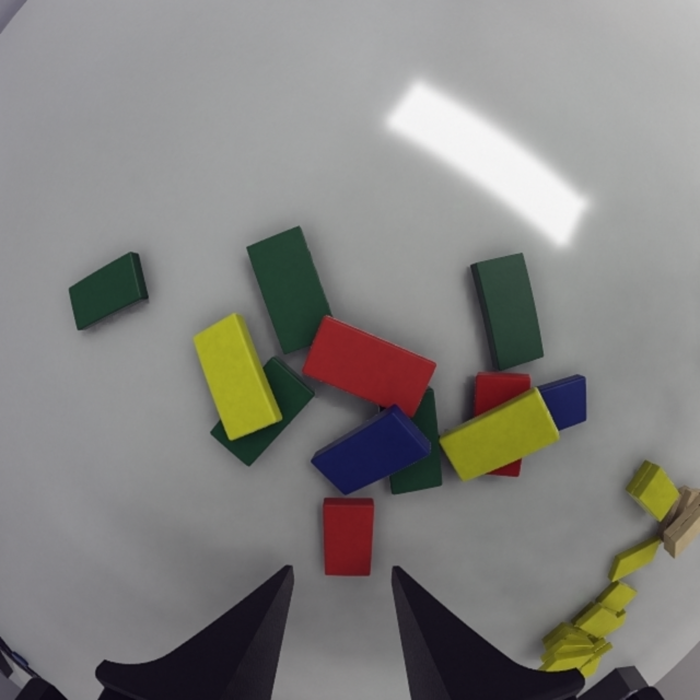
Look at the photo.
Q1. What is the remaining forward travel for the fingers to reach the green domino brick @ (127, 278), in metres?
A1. Approx. 0.019 metres

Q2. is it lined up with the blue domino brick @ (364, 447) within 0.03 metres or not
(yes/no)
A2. No

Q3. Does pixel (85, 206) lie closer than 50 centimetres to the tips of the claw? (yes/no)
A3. Yes

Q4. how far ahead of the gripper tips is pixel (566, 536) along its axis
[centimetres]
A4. Approx. 2.6 centimetres

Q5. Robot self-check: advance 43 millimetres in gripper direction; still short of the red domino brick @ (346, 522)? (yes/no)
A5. No

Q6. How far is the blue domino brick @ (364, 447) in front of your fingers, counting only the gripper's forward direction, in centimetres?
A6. Approx. 1.1 centimetres

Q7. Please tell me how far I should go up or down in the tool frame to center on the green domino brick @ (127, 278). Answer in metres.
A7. Up by 0.115 metres

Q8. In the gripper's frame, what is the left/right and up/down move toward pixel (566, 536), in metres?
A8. Right by 0.121 metres, down by 0.019 metres

